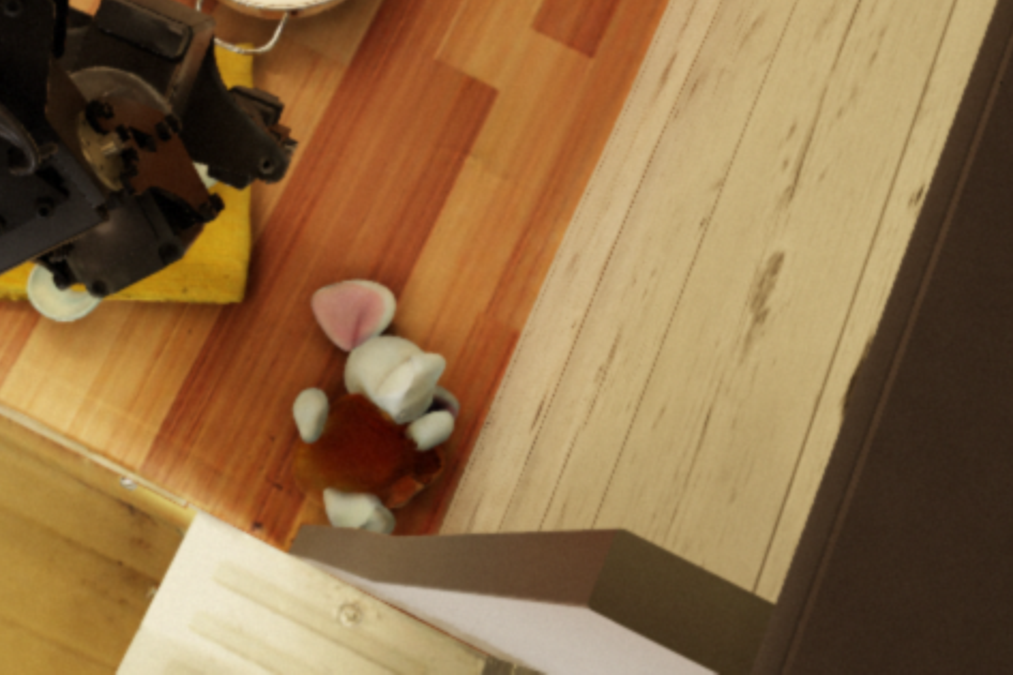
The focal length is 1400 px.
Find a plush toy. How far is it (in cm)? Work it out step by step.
Location: (392, 425)
Edges: (299, 394), (453, 422)
Span in the image = sqrt((453 - 299)^2 + (422 - 394)^2) = 157 px
Real span: about 5.6 cm
Depth = focal length * real span / span in the image = 1400 * 5.6 / 157 = 49.9 cm
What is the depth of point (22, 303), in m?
0.525
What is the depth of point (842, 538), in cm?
17.0
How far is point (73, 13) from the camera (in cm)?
45.0
